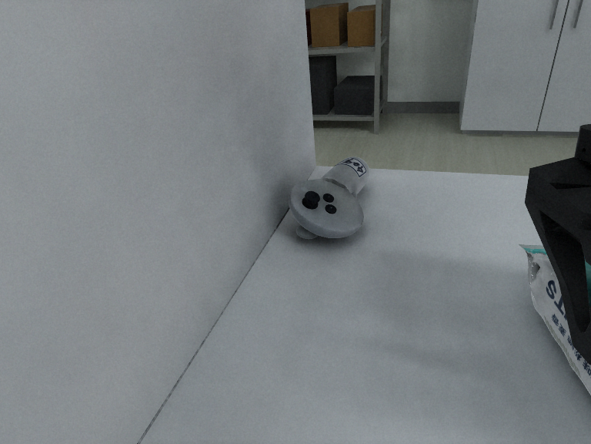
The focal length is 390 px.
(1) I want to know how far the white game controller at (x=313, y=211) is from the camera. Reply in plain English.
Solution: 339 mm or so.
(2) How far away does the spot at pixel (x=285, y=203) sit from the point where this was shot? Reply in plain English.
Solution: It's roughly 396 mm from the lens.
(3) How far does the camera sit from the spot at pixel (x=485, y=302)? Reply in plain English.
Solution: 275 mm, roughly.
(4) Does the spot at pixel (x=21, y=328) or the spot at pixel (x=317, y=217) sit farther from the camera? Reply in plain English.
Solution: I think the spot at pixel (x=317, y=217).
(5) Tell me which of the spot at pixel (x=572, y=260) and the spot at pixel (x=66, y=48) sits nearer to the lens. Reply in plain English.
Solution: The spot at pixel (x=66, y=48).
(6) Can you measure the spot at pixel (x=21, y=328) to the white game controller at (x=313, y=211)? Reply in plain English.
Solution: 234 mm or so.
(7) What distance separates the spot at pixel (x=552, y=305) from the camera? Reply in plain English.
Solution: 226 mm.
